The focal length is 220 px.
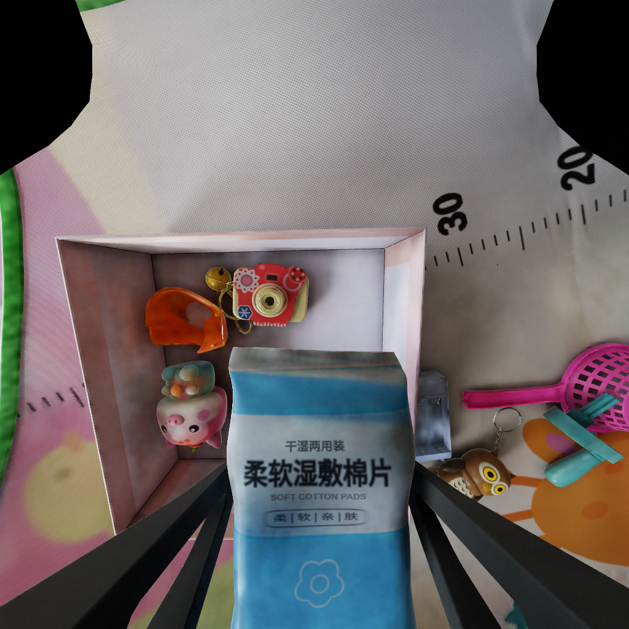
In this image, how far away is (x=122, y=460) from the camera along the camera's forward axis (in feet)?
0.485

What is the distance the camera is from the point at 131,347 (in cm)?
15.7

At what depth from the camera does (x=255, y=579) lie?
0.073m

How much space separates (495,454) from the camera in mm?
189

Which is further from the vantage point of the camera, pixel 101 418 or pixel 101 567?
pixel 101 418

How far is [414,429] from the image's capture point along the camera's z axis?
12.9 centimetres

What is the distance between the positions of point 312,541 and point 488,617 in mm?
58

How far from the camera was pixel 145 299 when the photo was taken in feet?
0.562

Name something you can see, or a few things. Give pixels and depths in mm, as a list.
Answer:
- teal toy (582, 461): 189 mm
- blue white soft package (320, 451): 79 mm
- pink toy strainer (518, 399): 196 mm
- pig toy (185, 414): 155 mm

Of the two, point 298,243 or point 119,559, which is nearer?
point 119,559

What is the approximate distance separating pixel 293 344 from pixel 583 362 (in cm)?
25.3

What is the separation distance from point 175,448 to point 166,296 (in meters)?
0.144

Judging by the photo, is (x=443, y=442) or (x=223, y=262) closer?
(x=223, y=262)

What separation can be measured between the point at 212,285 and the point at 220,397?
0.088 meters

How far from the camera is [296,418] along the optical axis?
0.083 meters

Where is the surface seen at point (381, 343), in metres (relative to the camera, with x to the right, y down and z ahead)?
(0.059, 0.025, 0.188)

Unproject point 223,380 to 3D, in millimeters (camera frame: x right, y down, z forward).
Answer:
(-82, 59, 194)

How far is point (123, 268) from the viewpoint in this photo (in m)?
0.152
